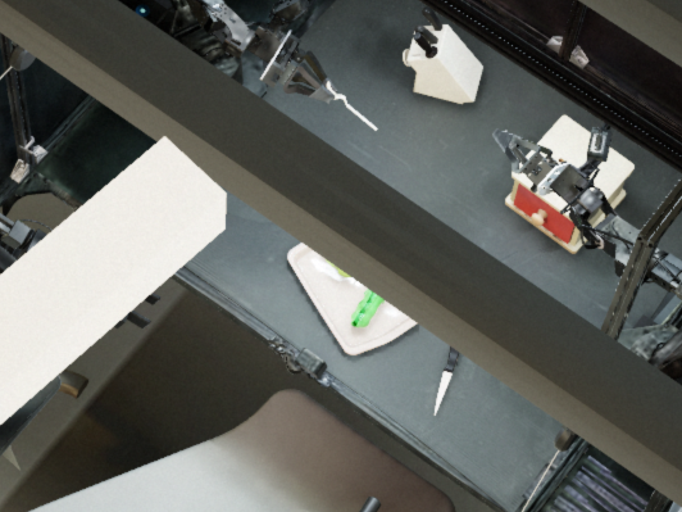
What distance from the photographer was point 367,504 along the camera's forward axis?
139.49 inches

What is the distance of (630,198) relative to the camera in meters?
3.912

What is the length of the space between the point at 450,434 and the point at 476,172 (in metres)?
0.482

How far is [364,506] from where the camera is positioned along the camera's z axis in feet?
11.624

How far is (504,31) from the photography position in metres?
2.537

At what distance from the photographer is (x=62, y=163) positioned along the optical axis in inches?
152.85

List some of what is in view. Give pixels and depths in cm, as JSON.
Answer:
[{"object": "knife block", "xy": [444, 82], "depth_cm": 391.8}]

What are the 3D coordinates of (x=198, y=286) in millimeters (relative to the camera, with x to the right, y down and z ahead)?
(-238, 51, 3799)

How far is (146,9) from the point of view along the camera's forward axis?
154.78 inches

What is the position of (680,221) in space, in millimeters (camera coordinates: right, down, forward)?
(578, -59, 3899)

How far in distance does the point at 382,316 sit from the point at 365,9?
1.944ft

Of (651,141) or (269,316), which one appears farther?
(269,316)

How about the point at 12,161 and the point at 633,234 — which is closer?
the point at 633,234

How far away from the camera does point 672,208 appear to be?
8.074 feet

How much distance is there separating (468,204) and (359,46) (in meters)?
0.356

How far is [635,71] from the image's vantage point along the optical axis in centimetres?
393.2

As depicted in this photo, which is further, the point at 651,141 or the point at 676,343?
the point at 676,343

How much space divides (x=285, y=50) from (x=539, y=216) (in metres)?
0.511
